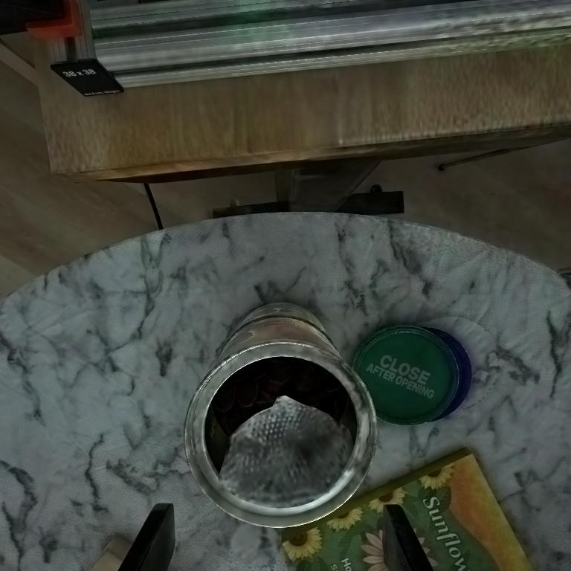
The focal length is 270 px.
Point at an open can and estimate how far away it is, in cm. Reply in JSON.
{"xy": [299, 409], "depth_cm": 14.0}
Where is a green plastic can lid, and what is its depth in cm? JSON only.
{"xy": [428, 372], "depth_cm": 23.0}
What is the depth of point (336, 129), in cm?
25.3
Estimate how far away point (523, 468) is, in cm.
25.1
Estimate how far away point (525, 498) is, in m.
0.25
